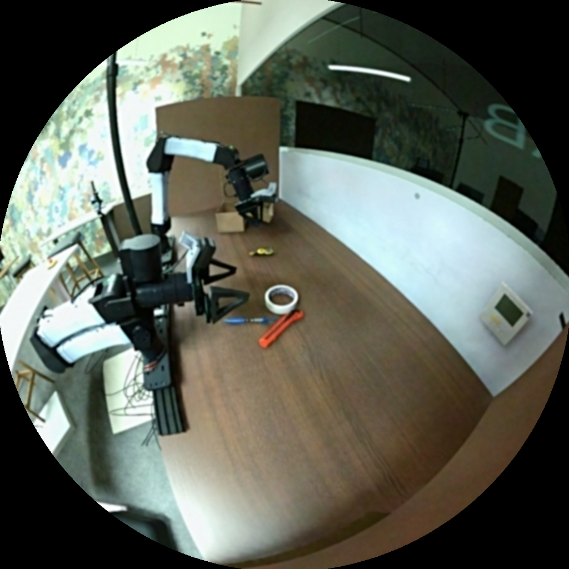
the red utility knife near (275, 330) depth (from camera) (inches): 19.4
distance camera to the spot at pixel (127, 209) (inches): 14.6
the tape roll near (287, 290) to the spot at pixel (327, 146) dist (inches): 30.3
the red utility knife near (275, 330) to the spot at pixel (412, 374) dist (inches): 14.7
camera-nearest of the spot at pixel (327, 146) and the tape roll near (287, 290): tape roll near (287, 290)
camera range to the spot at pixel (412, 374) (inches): 15.4
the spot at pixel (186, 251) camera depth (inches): 16.0
